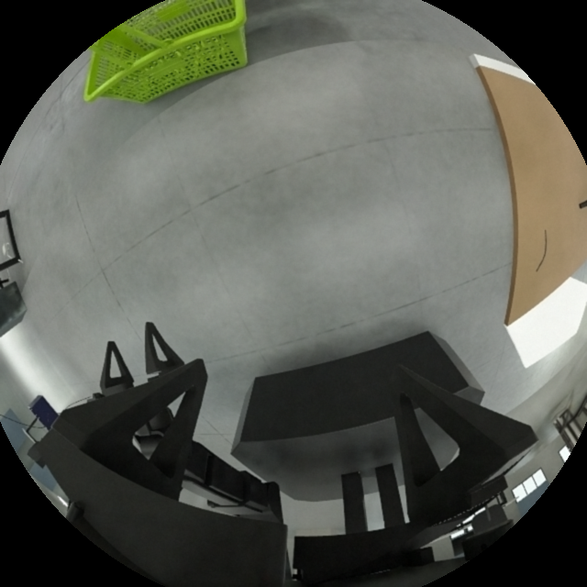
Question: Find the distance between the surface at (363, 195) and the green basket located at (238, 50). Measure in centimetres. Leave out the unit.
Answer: 40.5

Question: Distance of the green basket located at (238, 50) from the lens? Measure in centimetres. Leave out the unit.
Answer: 22.3

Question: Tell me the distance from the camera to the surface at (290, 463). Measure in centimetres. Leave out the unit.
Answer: 42.0

